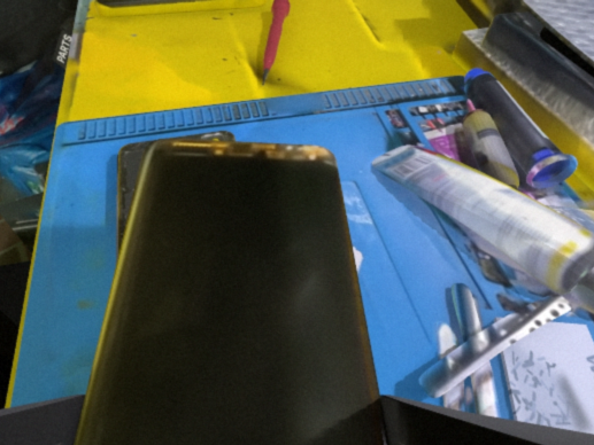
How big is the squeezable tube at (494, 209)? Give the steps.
Physical size ≈ 12.2 cm
Edge pixels: (400, 146), (592, 275)
Size in pixels = √((592 - 400)² + (275 - 146)²) = 231 px
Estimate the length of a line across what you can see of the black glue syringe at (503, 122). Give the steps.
Physical size ≈ 9.5 cm
Edge pixels: (465, 84), (562, 181)
Size in pixels = √((562 - 465)² + (181 - 84)²) = 137 px
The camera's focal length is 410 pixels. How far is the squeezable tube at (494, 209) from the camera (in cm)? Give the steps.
Depth = focal length × physical size / size in pixels = 410 × 12.2 / 231 = 21.7 cm
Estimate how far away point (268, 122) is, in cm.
28.9
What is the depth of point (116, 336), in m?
0.121
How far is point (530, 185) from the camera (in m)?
0.243
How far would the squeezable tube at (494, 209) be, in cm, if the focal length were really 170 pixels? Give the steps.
Depth = focal length × physical size / size in pixels = 170 × 12.2 / 231 = 9.0 cm
